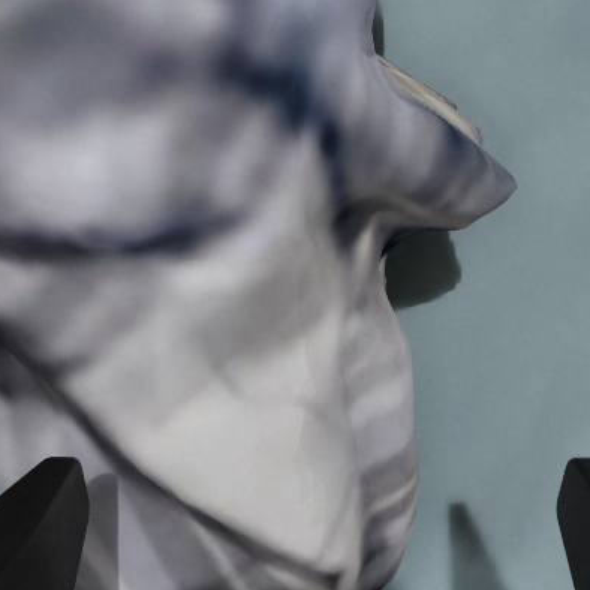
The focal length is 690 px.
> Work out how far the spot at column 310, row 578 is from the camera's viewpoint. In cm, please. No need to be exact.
Depth: 11 cm.
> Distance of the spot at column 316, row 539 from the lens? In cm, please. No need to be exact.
Looks like 10 cm.
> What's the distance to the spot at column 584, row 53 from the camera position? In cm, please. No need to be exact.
It's 18 cm away.
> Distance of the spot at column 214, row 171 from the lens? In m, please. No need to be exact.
Around 0.09 m.
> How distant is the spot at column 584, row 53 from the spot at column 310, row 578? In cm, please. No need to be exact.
About 15 cm, straight-line.
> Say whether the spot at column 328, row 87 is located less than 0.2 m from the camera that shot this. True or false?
true
